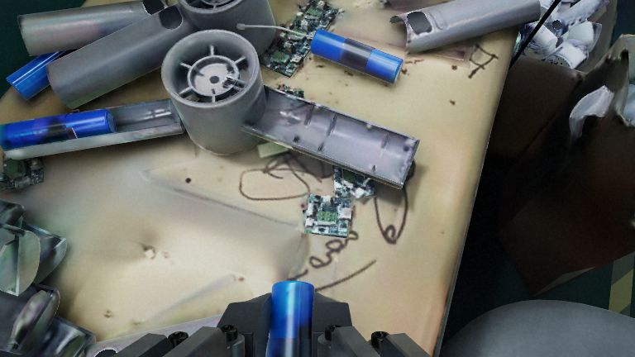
distance camera to point [21, 337]:
8.2 inches
distance camera to point [10, 172]:
10.7 inches
distance camera to the open grey fan housing near [205, 66]:
10.5 inches
distance camera to the blue battery near [363, 54]:
11.8 inches
distance camera to point [360, 168]:
10.2 inches
distance camera to the grey handle cover near [465, 26]:
12.3 inches
depth at point [590, 303]:
36.0 inches
farther from camera (point [356, 28] vs point [35, 144]):
point [356, 28]
